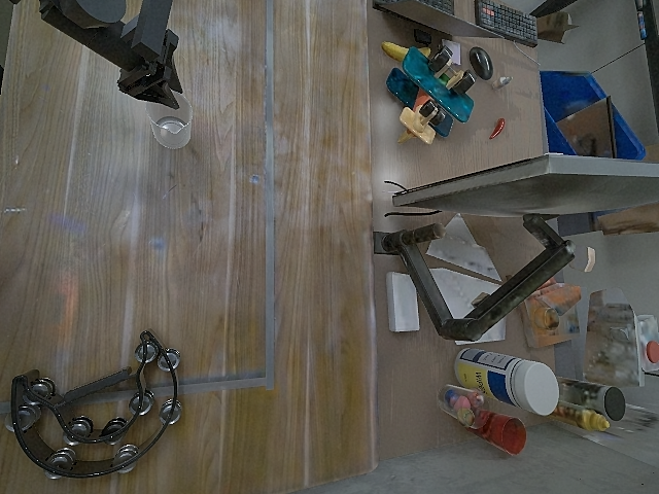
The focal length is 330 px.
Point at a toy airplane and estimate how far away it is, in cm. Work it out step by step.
Location: (449, 96)
Endpoints: (430, 59), (433, 139)
Apparent span = sqrt((433 - 430)^2 + (139 - 59)^2) = 80 px
True span: about 21.9 cm
Depth = focal length * true span / apparent span = 330 * 21.9 / 80 = 90.3 cm
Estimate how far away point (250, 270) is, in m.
0.69
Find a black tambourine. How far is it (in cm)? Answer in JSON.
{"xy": [51, 465], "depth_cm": 50.0}
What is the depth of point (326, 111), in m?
0.82
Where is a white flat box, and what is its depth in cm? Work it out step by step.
Location: (405, 309)
Endpoints: (400, 273), (404, 331)
Apparent span = sqrt((404 - 400)^2 + (331 - 273)^2) = 58 px
True span: about 14.4 cm
Depth = focal length * true span / apparent span = 330 * 14.4 / 58 = 81.9 cm
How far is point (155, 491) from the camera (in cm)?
58.0
